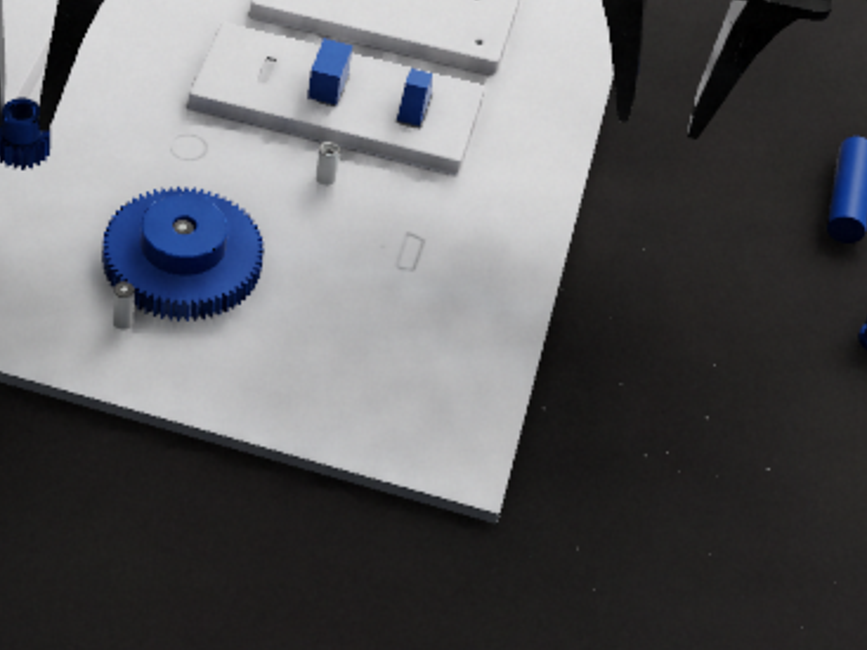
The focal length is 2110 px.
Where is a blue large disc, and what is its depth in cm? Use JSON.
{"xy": [171, 270], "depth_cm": 80.8}
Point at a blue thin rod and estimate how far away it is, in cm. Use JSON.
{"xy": [849, 178], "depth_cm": 86.1}
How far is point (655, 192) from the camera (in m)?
0.872
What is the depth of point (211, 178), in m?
0.861
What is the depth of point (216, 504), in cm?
75.3
